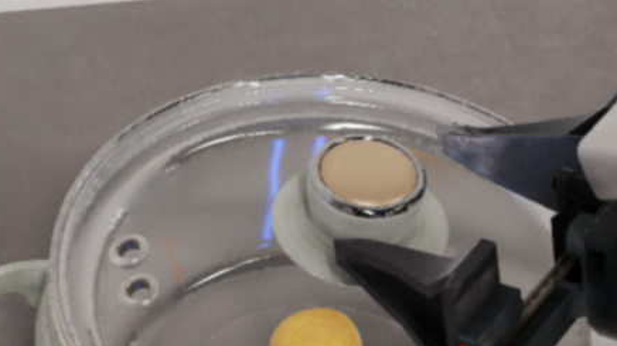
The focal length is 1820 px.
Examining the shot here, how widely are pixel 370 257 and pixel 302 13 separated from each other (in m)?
0.44

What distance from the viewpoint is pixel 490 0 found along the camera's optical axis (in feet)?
3.60

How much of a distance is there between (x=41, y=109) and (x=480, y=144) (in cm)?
35.3

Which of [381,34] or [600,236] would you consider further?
[381,34]

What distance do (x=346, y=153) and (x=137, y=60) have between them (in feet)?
1.14

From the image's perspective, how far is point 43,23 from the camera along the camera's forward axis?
3.411 ft

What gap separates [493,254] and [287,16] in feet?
1.57

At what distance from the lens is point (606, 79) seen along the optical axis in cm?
105.3

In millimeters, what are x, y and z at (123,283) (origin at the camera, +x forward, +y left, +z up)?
(697, 70, -42)

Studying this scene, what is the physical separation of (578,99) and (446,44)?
3.31 inches

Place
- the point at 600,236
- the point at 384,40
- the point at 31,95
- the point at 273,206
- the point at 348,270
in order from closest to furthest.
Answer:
the point at 600,236
the point at 348,270
the point at 273,206
the point at 31,95
the point at 384,40

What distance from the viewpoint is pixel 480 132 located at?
27.70 inches

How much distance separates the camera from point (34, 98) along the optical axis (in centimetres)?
99.3

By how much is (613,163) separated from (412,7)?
53.8 cm

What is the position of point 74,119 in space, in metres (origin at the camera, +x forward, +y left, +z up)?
(0.984, 0.126, 0.029)

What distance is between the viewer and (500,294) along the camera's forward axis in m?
0.61

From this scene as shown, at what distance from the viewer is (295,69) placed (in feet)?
3.38

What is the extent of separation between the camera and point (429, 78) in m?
1.04

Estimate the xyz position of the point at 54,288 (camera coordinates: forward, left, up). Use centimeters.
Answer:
(70.4, 9.8, -4.5)

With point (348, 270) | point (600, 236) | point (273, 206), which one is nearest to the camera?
point (600, 236)

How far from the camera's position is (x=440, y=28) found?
1072 millimetres

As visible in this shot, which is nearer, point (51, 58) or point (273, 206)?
point (273, 206)

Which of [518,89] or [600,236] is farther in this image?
[518,89]
